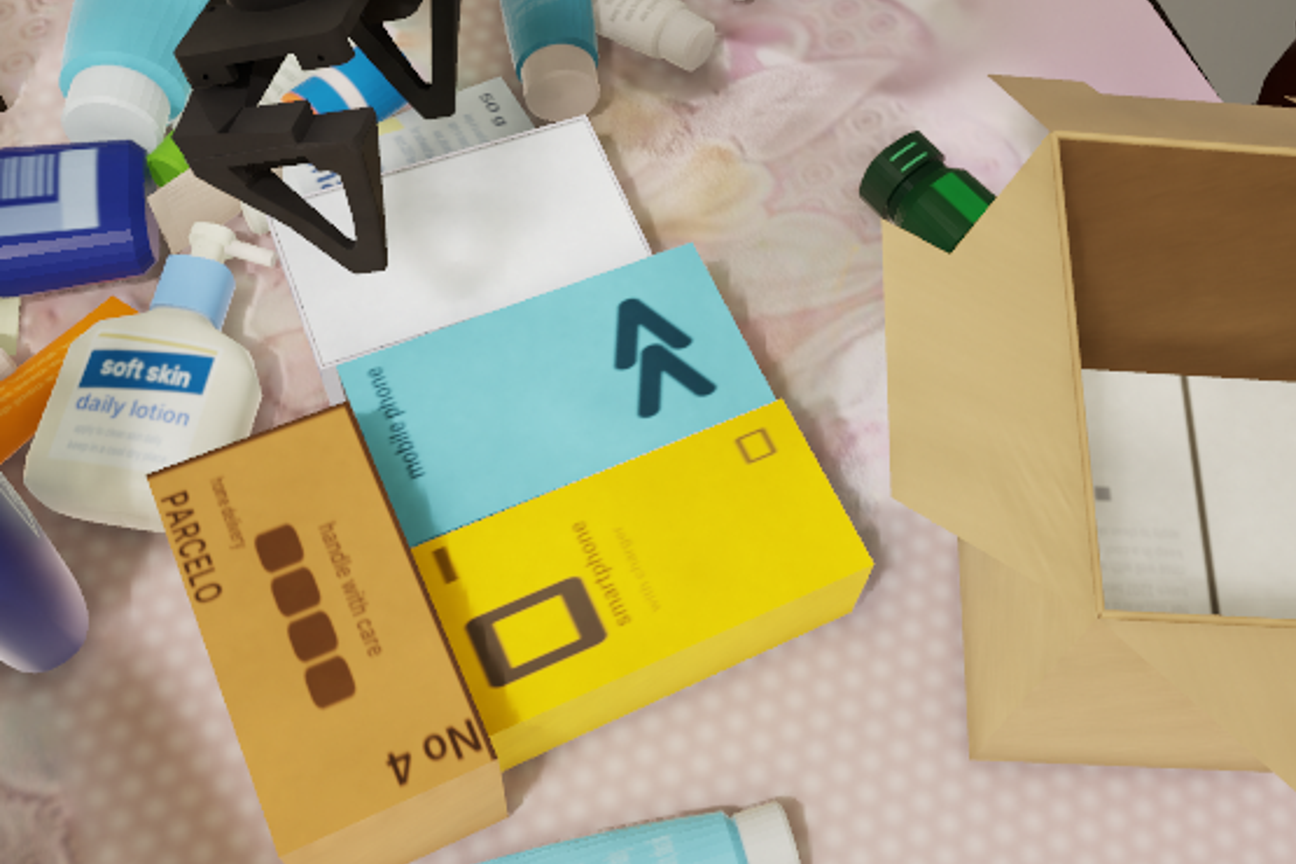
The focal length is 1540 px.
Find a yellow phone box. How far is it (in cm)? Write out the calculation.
Pixel: (746, 538)
Endpoints: (606, 469), (693, 684)
Size in the image = √((693 - 606)² + (684 - 469)²) = 232 px
Physical size ≈ 10.0 cm
Distance from the camera = focal length · physical size / size in the image = 1540 · 10.0 / 232 = 66.4 cm
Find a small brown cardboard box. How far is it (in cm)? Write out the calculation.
Pixel: (349, 598)
Endpoints: (251, 436), (408, 863)
Size in the image = √((408 - 251)² + (863 - 436)²) = 455 px
Physical size ≈ 17.8 cm
Distance from the camera = focal length · physical size / size in the image = 1540 · 17.8 / 455 = 60.2 cm
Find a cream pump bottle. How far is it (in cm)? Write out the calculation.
Pixel: (122, 405)
Endpoints: (107, 523), (223, 226)
Size in the image = √((223 - 107)² + (523 - 226)²) = 319 px
Physical size ≈ 14.7 cm
Distance from the camera = focal length · physical size / size in the image = 1540 · 14.7 / 319 = 71.0 cm
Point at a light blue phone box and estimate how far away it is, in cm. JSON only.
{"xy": [542, 358], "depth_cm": 67.1}
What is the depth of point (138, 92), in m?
0.732
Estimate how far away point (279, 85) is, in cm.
76.8
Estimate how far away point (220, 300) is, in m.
0.704
